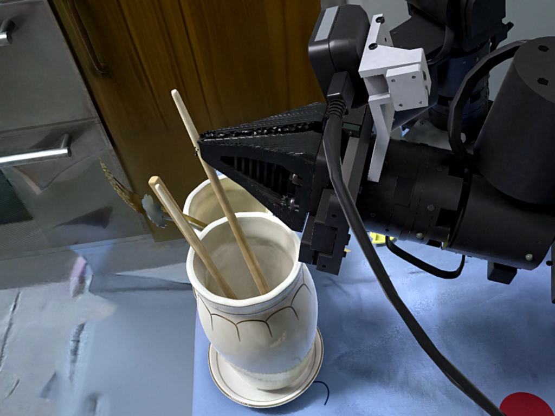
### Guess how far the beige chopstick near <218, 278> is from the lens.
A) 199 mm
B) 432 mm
B)

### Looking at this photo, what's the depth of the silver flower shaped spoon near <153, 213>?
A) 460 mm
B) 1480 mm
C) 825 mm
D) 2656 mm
A)

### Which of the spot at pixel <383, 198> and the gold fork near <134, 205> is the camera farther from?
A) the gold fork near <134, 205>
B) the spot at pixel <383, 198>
A)

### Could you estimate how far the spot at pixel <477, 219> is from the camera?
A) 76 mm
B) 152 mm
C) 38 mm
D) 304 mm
D)

